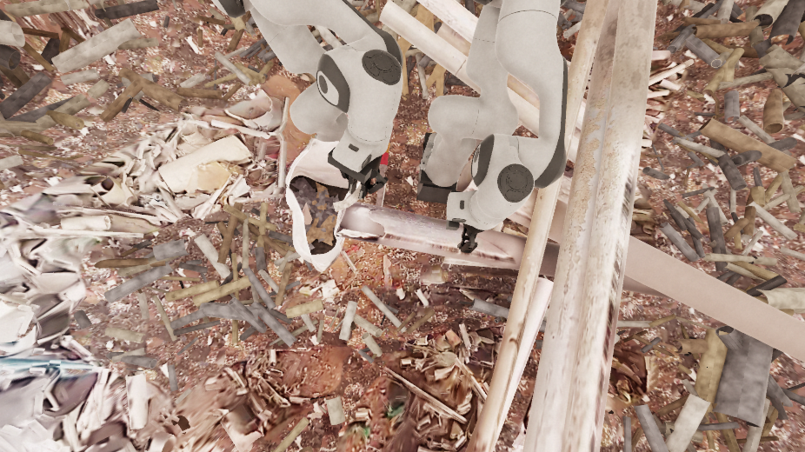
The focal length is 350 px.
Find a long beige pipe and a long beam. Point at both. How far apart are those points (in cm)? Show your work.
Long beige pipe: at (522, 310), depth ~ 94.0 cm
Long beam: at (683, 290), depth ~ 102.7 cm
Difference across the image ~ 52.0 cm
Depth difference = 102.7 - 94.0 = 8.7 cm
Distance = sqrt(difference across the image**2 + depth difference**2) = sqrt(52.0**2 + 8.7**2) = 52.7 cm
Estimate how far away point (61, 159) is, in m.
1.268
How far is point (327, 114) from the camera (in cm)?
97.2
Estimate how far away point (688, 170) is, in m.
1.412
